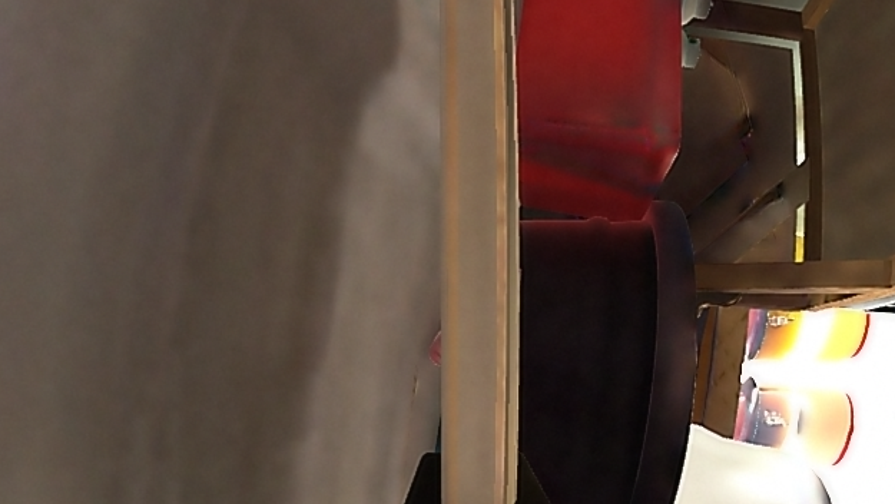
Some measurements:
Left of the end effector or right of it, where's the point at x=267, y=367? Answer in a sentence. That's left.
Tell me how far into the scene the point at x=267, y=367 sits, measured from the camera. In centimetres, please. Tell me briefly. Estimated at 15.0 centimeters.
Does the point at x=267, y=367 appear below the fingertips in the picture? No.
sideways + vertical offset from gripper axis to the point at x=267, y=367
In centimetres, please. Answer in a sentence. The gripper should go 4.9 centimeters left and 1.0 centimeters down.
